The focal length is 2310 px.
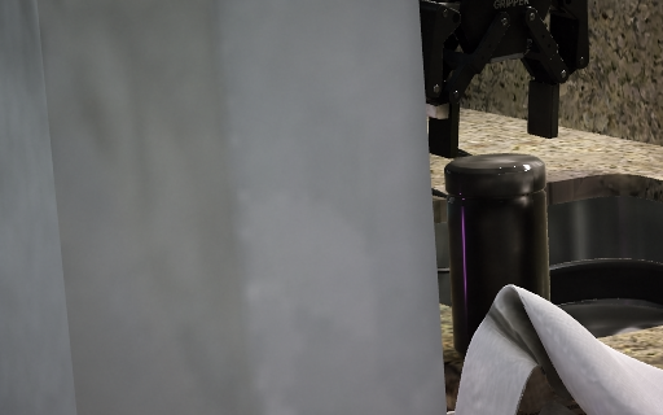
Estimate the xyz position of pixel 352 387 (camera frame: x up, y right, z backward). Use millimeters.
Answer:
(-62, 7, -798)

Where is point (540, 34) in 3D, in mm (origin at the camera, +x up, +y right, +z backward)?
(113, 136, -1503)

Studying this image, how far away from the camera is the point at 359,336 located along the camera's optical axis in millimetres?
796

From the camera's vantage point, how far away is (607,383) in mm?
1108

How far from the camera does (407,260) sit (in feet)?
2.62

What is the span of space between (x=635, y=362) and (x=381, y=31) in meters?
0.46

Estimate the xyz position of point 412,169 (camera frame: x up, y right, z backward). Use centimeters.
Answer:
(1.3, 2.8, -79.2)

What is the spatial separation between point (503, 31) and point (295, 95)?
2.353 ft

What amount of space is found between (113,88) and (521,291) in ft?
1.56

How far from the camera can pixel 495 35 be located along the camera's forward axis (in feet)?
4.83

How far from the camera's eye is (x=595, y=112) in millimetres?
2403

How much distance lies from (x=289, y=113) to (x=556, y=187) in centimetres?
139.5

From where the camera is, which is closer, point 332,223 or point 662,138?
point 332,223

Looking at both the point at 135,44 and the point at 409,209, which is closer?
the point at 135,44

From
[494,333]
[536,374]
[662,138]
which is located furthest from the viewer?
[662,138]

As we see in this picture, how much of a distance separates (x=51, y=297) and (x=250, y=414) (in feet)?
0.28

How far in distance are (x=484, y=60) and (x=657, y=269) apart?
51.9 cm

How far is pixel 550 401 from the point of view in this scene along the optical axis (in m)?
1.24

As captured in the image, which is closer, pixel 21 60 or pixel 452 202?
pixel 21 60

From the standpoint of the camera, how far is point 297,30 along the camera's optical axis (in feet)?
2.53

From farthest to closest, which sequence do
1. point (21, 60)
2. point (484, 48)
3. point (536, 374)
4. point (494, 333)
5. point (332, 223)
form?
point (484, 48) > point (536, 374) > point (494, 333) > point (332, 223) > point (21, 60)

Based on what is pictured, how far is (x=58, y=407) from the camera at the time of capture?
75.4cm

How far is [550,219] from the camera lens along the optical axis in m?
2.15
